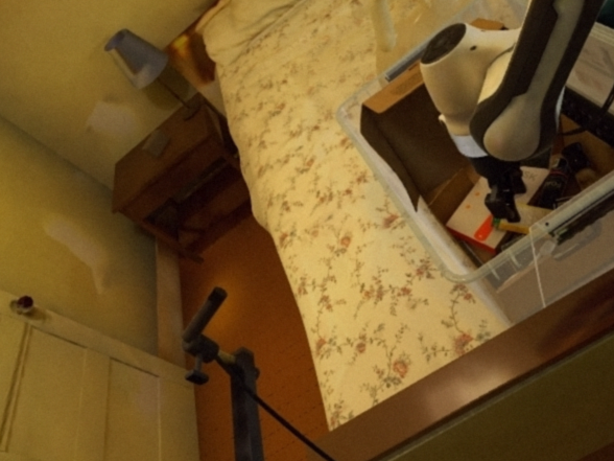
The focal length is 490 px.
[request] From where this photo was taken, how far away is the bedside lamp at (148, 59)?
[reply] Somewhere near 229.6 cm.
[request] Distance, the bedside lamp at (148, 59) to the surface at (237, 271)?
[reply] About 110.7 cm apart.
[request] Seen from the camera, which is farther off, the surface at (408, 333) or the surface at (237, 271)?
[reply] The surface at (237, 271) is the farther one.
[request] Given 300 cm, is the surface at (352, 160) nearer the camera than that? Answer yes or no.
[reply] Yes.
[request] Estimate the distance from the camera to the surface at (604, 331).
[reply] About 65.0 cm.
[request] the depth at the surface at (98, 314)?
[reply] Around 224.0 cm.
